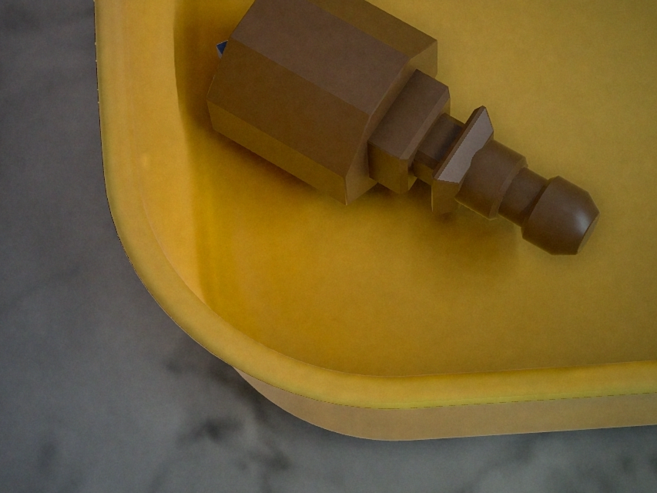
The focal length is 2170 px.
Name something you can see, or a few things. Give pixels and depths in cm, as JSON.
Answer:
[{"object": "brown plug-like fitting", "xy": [323, 65], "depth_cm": 41.0}]

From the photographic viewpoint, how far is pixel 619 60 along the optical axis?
1.466 ft

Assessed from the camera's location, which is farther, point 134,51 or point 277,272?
point 277,272

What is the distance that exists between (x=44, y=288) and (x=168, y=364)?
3.0 centimetres

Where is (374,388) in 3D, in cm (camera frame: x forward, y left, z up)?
(35.6, -0.8, -2.3)

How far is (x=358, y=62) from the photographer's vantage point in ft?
1.345

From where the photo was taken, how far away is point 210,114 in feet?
1.397

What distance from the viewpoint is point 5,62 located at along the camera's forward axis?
0.455 m

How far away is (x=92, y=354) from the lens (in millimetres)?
432

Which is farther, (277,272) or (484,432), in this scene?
(277,272)

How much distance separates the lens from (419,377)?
1.171ft

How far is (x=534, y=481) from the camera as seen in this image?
418 millimetres

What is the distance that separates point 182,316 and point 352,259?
7.8 centimetres

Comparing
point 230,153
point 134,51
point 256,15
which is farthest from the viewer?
point 230,153

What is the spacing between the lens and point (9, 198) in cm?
44.4

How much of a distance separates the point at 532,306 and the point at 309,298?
1.74 inches

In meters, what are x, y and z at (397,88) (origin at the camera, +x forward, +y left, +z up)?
(0.412, -0.013, 0.030)

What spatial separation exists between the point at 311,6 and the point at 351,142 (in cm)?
2.8
